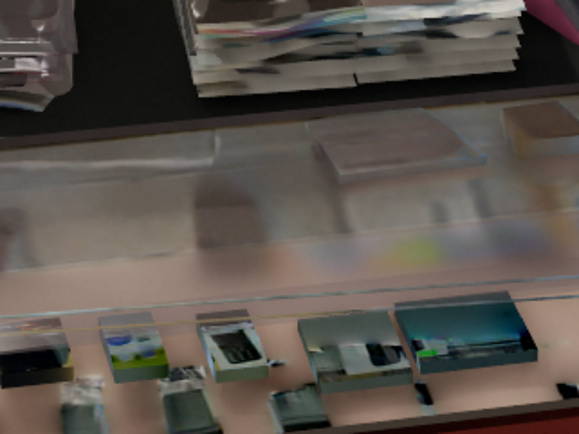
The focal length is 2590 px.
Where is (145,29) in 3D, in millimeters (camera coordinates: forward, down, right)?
(3026, -220, -169)

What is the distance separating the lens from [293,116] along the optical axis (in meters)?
2.95

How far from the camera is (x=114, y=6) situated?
305.3 centimetres

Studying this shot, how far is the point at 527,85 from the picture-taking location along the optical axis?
117.88 inches

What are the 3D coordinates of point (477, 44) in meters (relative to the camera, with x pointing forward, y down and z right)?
(2.966, -0.198, 0.215)

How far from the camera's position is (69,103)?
293.1 cm

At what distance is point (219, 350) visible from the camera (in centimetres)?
288.5

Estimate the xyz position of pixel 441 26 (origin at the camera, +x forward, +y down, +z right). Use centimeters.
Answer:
(292.5, -21.6, 17.1)

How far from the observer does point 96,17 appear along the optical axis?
119.58 inches

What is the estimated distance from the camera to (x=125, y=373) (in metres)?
2.84

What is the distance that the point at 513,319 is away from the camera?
2.97 meters

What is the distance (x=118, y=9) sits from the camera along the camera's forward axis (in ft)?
10.00
